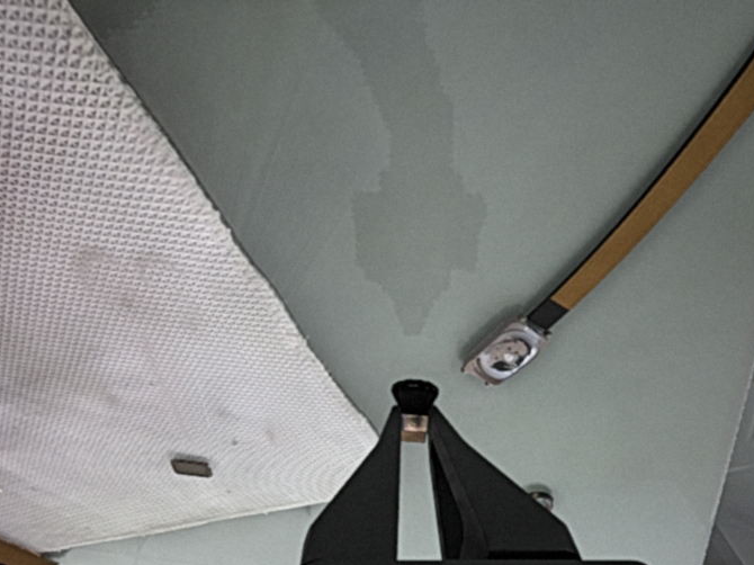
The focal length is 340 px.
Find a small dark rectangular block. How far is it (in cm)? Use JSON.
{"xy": [197, 468], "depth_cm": 25.1}
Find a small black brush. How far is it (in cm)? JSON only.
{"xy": [413, 407], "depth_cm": 14.1}
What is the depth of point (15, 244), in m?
0.151
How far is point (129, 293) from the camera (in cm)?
16.4
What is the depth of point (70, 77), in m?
0.113
